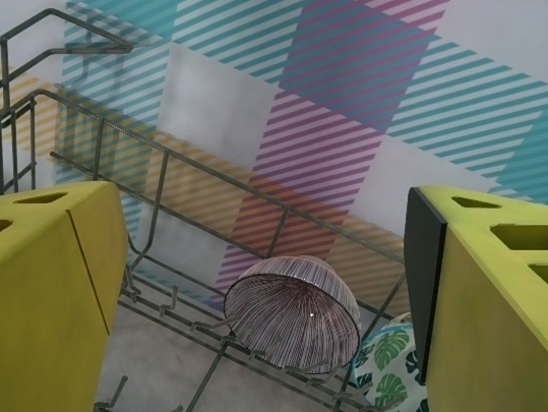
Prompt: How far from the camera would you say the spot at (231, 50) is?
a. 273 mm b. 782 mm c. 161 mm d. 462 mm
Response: d. 462 mm

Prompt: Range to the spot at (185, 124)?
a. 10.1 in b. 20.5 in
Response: b. 20.5 in

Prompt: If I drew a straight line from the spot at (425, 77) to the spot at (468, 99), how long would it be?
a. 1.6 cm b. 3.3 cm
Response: b. 3.3 cm

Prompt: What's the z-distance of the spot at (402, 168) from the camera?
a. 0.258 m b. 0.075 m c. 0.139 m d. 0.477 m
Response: d. 0.477 m

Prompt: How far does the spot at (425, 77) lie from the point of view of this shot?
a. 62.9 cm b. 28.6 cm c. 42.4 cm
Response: c. 42.4 cm

